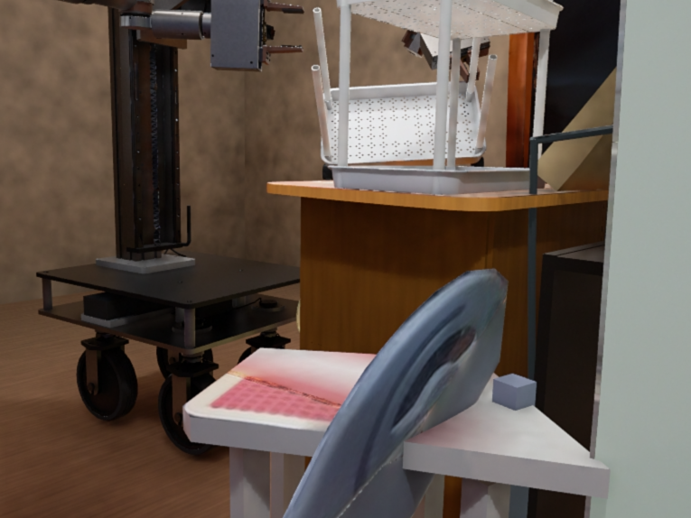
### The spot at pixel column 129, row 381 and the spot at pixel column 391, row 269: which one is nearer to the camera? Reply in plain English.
The spot at pixel column 391, row 269, by the look of it.

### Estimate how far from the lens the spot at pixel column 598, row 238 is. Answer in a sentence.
Its depth is about 4.0 feet.

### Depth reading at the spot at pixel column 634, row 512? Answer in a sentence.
The spot at pixel column 634, row 512 sits about 1.7 feet away.

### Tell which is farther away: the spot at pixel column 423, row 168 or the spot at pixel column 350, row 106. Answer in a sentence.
The spot at pixel column 350, row 106 is the farther one.

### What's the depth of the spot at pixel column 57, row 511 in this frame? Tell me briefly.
Estimated at 4.0 feet.

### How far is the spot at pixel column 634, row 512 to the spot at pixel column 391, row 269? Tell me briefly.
Around 1.9 feet, point to point.

